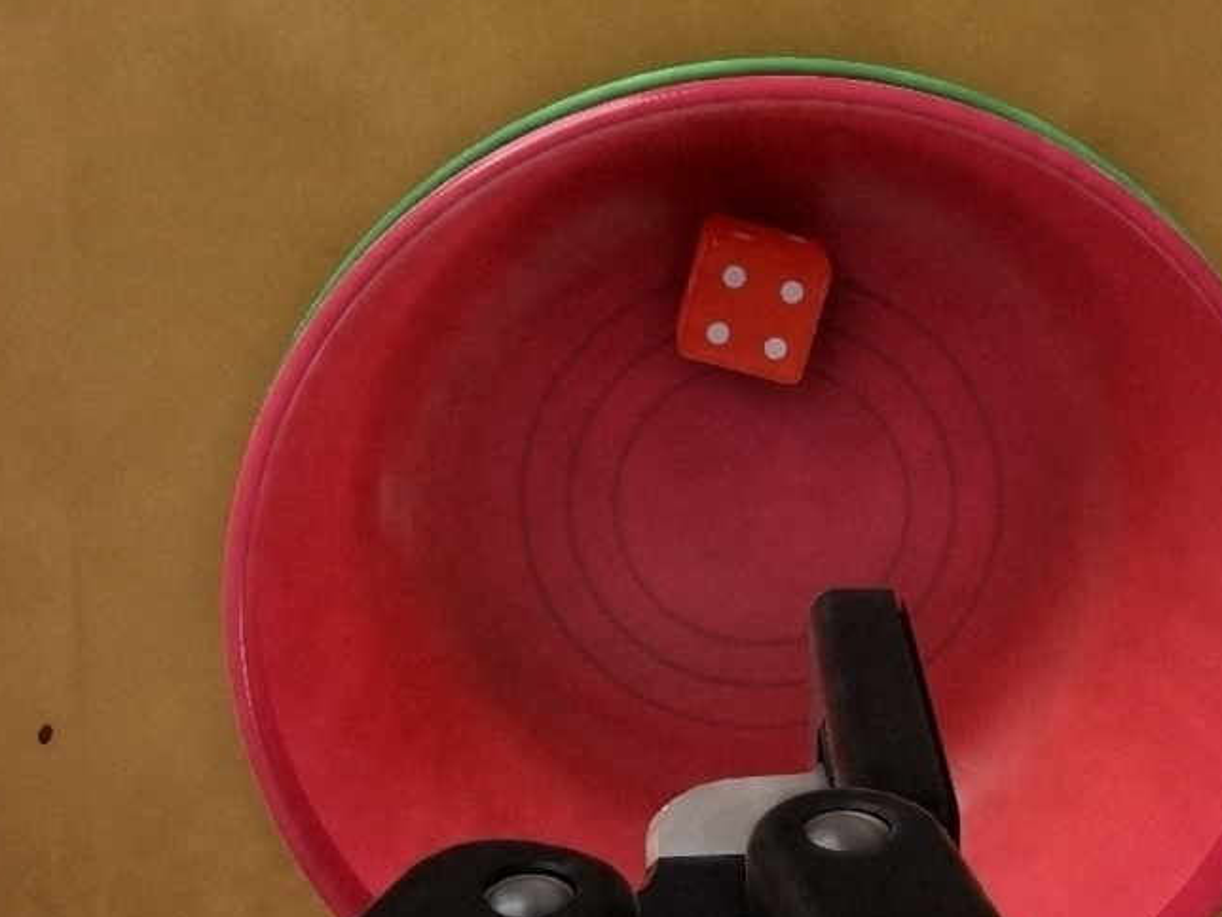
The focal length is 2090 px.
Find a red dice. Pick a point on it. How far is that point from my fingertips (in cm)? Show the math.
Where the fingertips would meet: at (1101, 696), depth ≈ 16.7 cm
Red dice: at (737, 270), depth ≈ 24.2 cm
Ahead = object depth - fingertip depth = 24.2 - 16.7 = 7.5 cm
Right of the fingertips ≈ -2.7 cm
Down from the fingertips ≈ -4.0 cm
Straight-line distance = sqrt(ahead^2 + right^2 + down^2) = sqrt(7.5^2 + (-2.7)^2 + (-4.0)^2) = 8.9 cm
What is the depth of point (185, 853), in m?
0.289
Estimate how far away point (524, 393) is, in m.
0.264
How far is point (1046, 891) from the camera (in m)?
0.258
